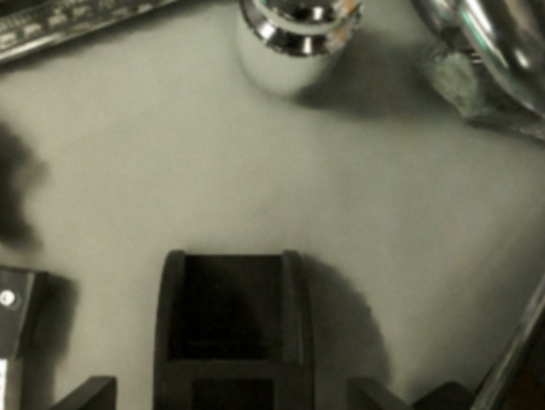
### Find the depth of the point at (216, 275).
18.2 cm

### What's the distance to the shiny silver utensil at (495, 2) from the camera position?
16.2 cm

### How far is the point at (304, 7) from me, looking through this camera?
13.2 cm

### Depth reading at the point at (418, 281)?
19.2 cm

